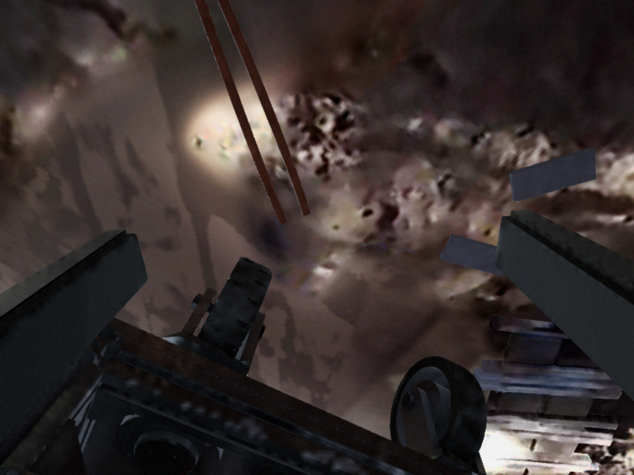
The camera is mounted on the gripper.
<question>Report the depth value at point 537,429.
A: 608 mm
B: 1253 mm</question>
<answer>A</answer>
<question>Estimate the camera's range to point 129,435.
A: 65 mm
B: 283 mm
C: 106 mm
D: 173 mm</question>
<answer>B</answer>
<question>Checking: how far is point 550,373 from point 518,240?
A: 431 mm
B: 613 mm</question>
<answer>B</answer>
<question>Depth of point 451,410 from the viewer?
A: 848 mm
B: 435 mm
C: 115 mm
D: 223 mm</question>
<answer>B</answer>
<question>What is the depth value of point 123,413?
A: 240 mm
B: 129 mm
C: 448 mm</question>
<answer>A</answer>
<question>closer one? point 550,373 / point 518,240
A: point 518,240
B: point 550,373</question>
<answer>A</answer>
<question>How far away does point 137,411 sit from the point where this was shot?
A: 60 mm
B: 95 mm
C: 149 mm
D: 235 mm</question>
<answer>D</answer>
